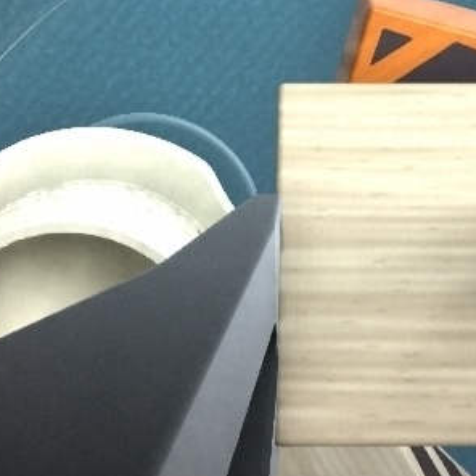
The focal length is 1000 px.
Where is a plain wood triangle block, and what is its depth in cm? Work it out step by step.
Position in the image: (426, 177)
Edge pixels: (419, 84), (419, 447)
Size in the image = 447 - 84 = 363 px
Real size ≈ 3.9 cm
Depth = focal length · real size / size in the image = 1000 · 3.9 / 363 = 10.7 cm
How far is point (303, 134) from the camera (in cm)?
10.8
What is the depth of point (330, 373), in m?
0.096
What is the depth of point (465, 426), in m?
0.093
